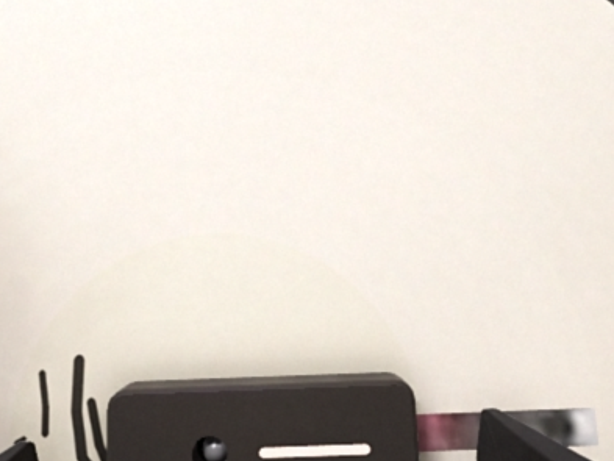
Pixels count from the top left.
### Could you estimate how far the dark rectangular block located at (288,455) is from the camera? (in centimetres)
about 11.4 cm

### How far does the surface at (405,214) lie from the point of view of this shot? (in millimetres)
about 131 mm

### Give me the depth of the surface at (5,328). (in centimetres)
about 12.3 cm

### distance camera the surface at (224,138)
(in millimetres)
about 130 mm

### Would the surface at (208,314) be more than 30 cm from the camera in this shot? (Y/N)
N

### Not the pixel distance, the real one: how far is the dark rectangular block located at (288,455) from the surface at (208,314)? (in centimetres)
about 3.7 cm

